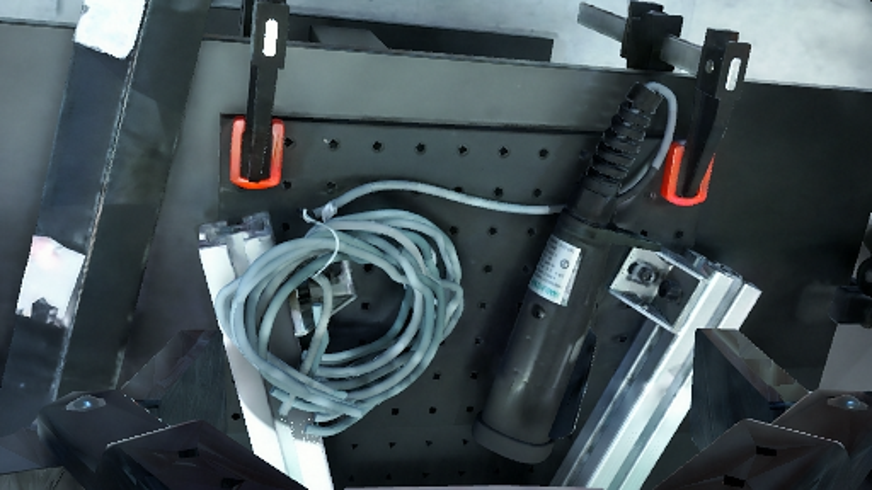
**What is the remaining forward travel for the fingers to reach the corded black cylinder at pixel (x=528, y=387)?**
It's 357 mm.

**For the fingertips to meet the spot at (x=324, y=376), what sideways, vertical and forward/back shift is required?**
To get to the spot at (x=324, y=376): 68 mm left, 118 mm down and 313 mm forward.

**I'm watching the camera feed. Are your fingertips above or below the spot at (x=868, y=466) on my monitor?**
In the shot, the fingertips are above the spot at (x=868, y=466).

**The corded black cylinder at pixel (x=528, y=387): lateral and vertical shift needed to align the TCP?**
54 mm right and 141 mm down should do it.

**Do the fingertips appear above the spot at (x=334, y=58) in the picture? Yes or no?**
No.

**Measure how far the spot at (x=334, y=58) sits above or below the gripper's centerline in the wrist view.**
Move 60 mm up.

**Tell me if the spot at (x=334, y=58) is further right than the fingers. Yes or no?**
No.

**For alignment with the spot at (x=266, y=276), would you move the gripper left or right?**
The answer is left.

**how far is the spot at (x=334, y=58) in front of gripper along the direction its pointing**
Estimated 342 mm.

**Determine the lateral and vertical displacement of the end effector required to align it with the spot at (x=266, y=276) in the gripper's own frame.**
To center the spot at (x=266, y=276) on the tool axis, the gripper moves 92 mm left and 50 mm down.

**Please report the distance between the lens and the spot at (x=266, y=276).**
I'd say 458 mm.

